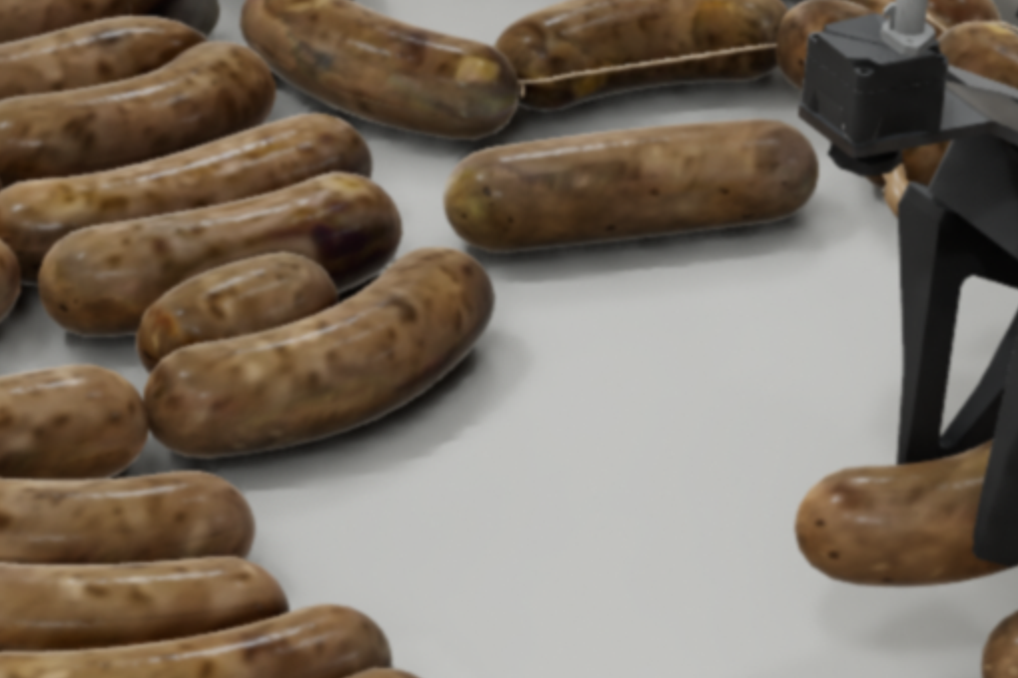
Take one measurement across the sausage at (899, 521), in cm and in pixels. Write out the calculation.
Real span: about 3.1 cm
Edge pixels: (889, 464), (911, 585)
Span in pixels = sqrt((911 - 889)^2 + (585 - 464)^2) = 123 px
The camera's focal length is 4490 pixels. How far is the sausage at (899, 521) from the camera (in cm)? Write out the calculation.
Depth = focal length * real span / span in pixels = 4490 * 3.1 / 123 = 113.2 cm
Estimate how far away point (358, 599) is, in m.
1.167
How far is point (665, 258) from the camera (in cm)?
132.5
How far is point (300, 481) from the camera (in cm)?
121.4
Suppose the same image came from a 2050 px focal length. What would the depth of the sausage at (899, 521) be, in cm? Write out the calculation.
Depth = focal length * real span / span in pixels = 2050 * 3.1 / 123 = 51.7 cm
